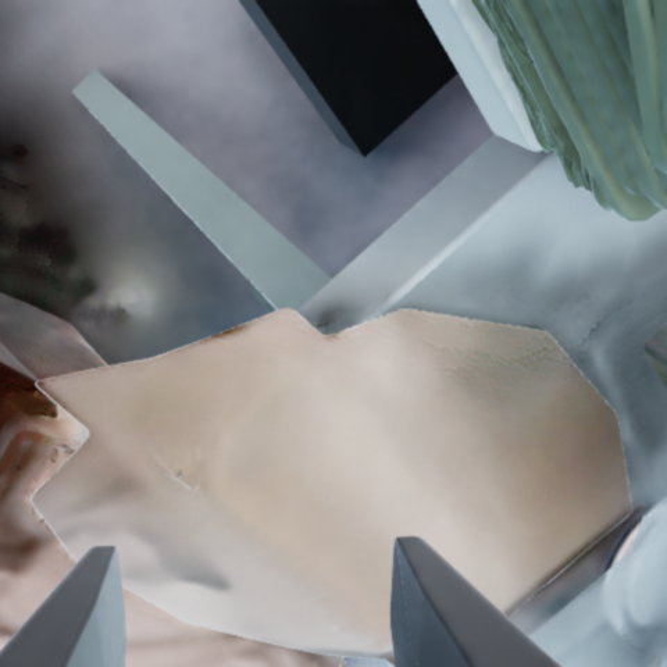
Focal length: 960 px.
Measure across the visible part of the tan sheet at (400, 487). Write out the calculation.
Real size ~ 31.5 cm
Endpoints: (43, 483), (629, 490)
Size in pixels = sqrt((629 - 43)**2 + (490 - 483)**2) = 586 px
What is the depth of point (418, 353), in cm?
42.5
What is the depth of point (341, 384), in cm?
41.3
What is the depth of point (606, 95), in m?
0.27
